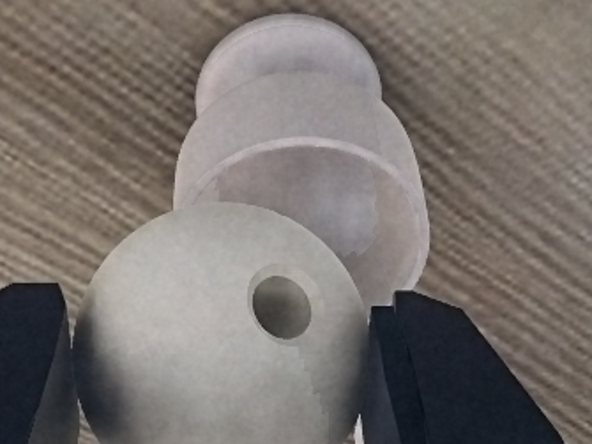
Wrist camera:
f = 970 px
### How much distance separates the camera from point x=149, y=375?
4.7 inches

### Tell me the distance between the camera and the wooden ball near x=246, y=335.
4.7 inches

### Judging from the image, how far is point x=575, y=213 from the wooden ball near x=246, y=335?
5.9 inches

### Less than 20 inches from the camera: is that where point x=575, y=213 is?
yes

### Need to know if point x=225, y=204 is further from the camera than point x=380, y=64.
no

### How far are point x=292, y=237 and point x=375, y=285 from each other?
2.5 inches

